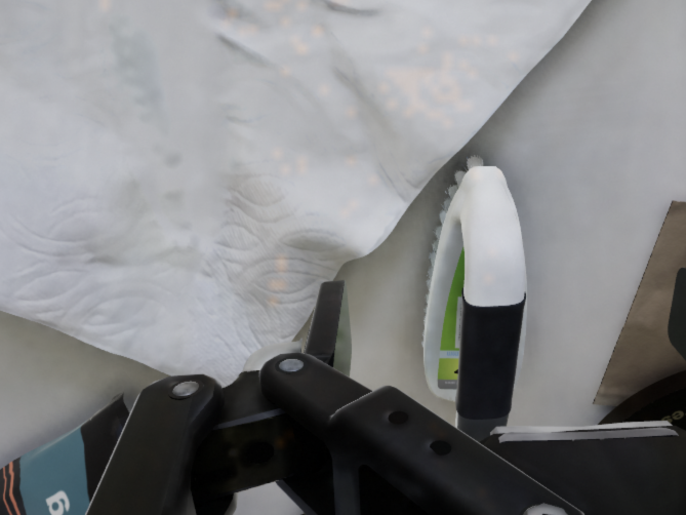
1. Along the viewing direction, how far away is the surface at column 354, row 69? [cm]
It's 20.1 centimeters away.
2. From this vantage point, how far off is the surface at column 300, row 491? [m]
0.115 meters, roughly.
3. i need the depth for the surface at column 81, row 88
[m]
Somewhere near 0.224 meters.
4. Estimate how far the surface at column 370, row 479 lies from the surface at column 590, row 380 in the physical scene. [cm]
Estimated: 22.0 centimeters.
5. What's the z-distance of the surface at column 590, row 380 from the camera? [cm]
Roughly 28.1 centimeters.
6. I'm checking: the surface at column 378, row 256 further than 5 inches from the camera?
yep
